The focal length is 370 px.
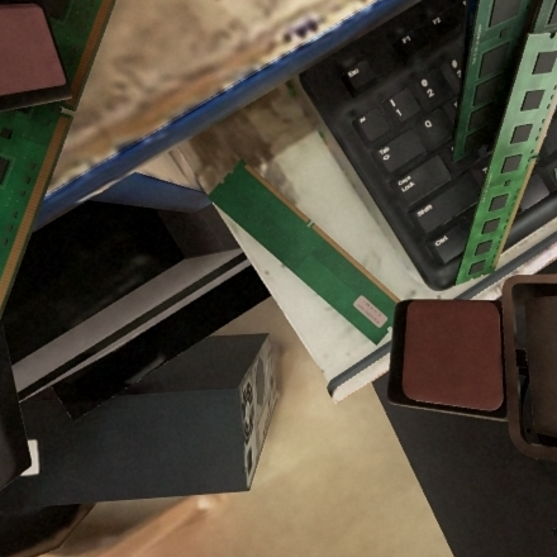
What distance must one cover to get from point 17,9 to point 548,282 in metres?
0.132

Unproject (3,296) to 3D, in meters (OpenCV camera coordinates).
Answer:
(-0.076, 0.003, 0.127)

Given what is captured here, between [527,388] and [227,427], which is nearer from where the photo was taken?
[527,388]

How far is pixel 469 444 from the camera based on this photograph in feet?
1.736

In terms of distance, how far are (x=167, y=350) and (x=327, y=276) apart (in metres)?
0.474

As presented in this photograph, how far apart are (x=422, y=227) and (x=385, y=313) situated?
0.058m

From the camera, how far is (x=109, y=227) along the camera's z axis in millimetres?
229

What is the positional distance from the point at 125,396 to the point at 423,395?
0.666 meters

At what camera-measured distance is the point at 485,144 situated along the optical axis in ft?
0.560

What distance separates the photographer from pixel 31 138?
4.70 inches

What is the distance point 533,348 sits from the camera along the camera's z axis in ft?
0.236

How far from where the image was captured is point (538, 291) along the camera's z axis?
0.077 metres

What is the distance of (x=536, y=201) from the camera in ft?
0.579

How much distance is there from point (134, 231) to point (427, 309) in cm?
18.7

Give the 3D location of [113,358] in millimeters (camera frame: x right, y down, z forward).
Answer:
(-236, 111, 655)

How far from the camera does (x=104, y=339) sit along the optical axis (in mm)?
448

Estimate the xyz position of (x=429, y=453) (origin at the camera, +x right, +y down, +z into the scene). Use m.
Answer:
(0.227, 0.245, 0.539)

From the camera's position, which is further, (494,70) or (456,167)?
(456,167)

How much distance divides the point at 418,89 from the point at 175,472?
0.680 metres

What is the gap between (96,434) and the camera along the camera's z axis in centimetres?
69.0

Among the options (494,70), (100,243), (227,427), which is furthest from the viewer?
(227,427)

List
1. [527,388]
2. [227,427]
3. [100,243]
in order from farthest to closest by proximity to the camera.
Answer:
[227,427], [527,388], [100,243]

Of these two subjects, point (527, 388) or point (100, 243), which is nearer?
point (100, 243)
